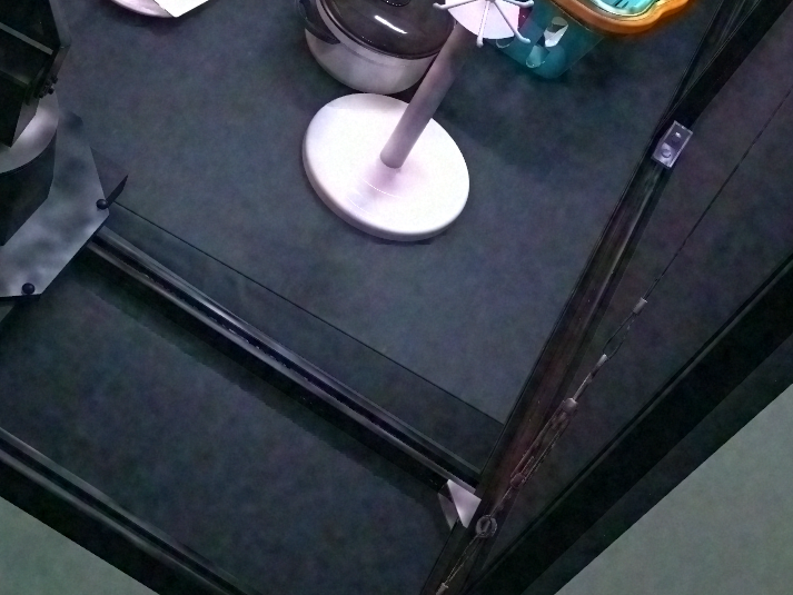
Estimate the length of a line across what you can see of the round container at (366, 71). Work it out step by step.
Physical size ≈ 11.6 cm
Edges: (294, 11), (414, 84)
Apparent size = √((414 - 294)² + (84 - 11)²) = 140 px
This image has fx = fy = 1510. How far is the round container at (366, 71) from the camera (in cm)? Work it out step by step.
Distance = focal length · physical size / apparent size = 1510 · 11.6 / 140 = 125.1 cm
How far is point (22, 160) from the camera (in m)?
0.94
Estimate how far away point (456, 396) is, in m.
1.12
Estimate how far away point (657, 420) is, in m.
0.67
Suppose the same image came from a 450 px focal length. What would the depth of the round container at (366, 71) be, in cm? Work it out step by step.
Distance = focal length · physical size / apparent size = 450 · 11.6 / 140 = 37.3 cm
